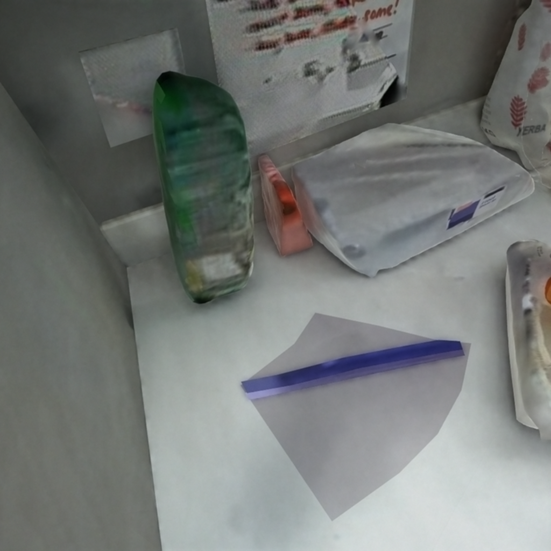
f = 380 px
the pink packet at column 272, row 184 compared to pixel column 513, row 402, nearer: Pixel column 513, row 402
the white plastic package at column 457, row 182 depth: 508 millimeters
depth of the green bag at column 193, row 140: 446 millimeters
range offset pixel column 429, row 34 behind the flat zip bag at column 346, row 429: 122 millimeters
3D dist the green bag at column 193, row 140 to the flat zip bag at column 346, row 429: 376 millimeters
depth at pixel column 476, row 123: 688 millimeters
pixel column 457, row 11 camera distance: 546 millimeters
